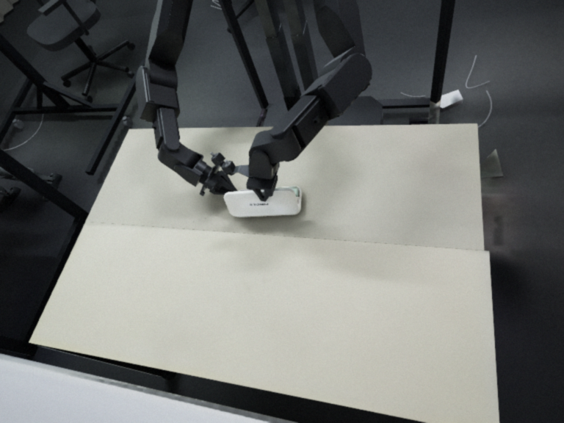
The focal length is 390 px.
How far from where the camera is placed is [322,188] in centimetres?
112.2

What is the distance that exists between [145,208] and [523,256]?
1.534 metres

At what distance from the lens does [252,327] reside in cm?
96.9

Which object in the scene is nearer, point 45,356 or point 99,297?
point 99,297

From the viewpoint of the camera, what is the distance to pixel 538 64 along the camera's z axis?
2107mm

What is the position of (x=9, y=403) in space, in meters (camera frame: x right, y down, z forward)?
(-0.177, 0.125, 0.251)

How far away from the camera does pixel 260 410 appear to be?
1.591 meters

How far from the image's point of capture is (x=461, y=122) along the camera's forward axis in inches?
80.51

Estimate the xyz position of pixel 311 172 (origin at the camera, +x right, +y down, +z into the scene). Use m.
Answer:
(0.089, -0.118, 1.159)

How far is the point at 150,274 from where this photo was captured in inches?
44.07

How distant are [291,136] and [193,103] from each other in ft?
6.485

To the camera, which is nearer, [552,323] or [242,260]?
[242,260]

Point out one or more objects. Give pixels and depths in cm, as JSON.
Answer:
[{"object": "white pencil case", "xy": [238, 199], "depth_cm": 106.6}]

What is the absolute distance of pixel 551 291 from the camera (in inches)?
60.99

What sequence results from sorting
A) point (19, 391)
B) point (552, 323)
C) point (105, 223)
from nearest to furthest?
point (19, 391)
point (105, 223)
point (552, 323)

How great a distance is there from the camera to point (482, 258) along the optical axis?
91.7 cm

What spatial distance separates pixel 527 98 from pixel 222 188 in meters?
1.778

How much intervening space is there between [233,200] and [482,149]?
57.48 inches
